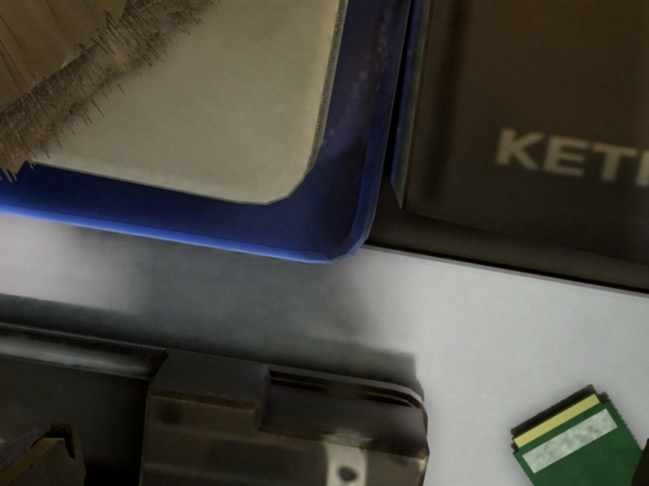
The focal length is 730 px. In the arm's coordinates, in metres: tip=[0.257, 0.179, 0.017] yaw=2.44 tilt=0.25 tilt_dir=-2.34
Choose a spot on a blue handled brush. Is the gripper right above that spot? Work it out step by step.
Blue handled brush: pixel (71, 45)
Where the gripper would land: (349, 264)
Offset right in the picture ≈ -0.040 m
Offset up in the picture ≈ 0.055 m
Picture right, in the arm's axes = (cos(yaw), sin(yaw)) = (cos(2.44), sin(2.44)) = (-0.764, 0.645)
Picture up, in the arm's axes = (-sin(yaw), cos(yaw)) = (-0.645, -0.764)
Move = offset right · picture right + offset up · picture up = -0.040 · (-0.764, 0.645) + 0.055 · (-0.645, -0.764) = (-0.005, -0.068) m
Target = tip + move = (0.257, 0.179) + (-0.005, -0.068) = (0.252, 0.111) m
Distance to move = √((-0.005)² + (-0.068)²) = 0.068 m
Lined up (within 0.02 m)? 0.068 ≥ 0.02, so no
